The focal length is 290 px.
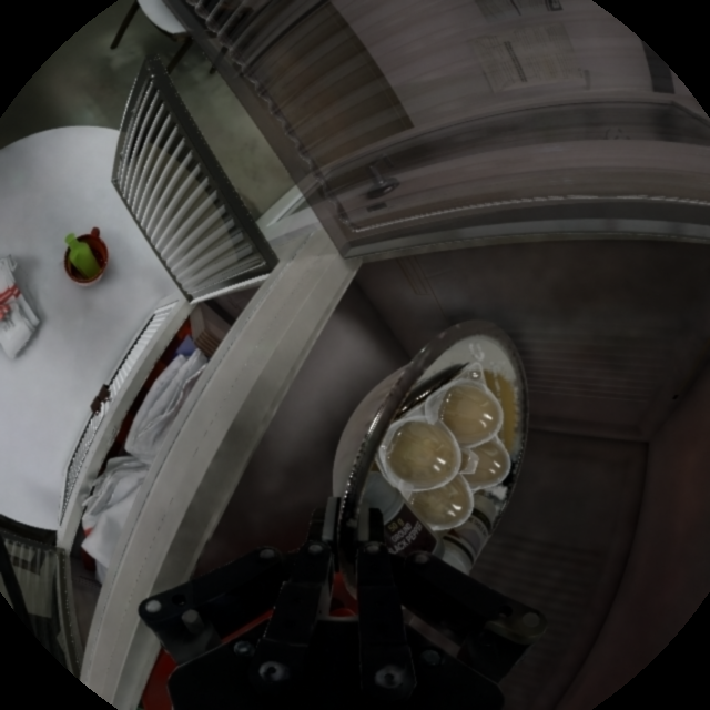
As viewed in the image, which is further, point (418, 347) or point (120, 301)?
point (120, 301)

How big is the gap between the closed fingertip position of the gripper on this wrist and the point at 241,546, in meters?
0.079

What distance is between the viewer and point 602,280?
0.117 metres

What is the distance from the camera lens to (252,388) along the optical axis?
11.1 cm

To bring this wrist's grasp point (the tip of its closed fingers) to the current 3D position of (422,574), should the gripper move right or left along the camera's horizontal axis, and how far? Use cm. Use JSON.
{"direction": "right", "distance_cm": 2.7}

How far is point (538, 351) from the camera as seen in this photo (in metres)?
0.194

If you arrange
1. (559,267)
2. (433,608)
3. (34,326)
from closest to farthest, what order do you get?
1. (433,608)
2. (559,267)
3. (34,326)

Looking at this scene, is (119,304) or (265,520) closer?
(265,520)

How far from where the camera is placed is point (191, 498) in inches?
3.57

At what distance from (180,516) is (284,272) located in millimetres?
139

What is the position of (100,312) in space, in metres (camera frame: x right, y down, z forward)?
(-0.519, -0.087, 0.437)

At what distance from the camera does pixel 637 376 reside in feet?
0.498

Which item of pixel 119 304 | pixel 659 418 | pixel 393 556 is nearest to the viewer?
pixel 393 556

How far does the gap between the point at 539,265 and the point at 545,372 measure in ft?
0.367

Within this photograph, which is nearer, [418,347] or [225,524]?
[225,524]

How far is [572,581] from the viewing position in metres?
0.171

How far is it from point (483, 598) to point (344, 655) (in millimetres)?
46

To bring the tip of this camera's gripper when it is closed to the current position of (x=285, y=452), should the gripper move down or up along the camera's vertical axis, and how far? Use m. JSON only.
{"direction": "up", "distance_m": 0.021}

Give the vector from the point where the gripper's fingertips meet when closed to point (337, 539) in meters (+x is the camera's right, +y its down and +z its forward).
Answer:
(-0.003, -0.006, -0.033)

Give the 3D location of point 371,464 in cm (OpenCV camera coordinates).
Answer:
(0.6, 4.4, 11.2)

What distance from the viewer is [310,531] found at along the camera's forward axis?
111 mm

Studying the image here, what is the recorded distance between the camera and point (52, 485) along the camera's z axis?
33.7cm

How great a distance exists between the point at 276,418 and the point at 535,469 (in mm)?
283

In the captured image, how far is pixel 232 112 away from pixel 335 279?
6.124 ft

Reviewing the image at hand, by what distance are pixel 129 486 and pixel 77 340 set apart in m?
0.377

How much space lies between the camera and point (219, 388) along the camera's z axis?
126 mm

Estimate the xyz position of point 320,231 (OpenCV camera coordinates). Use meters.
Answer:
(-0.023, -0.080, 0.178)
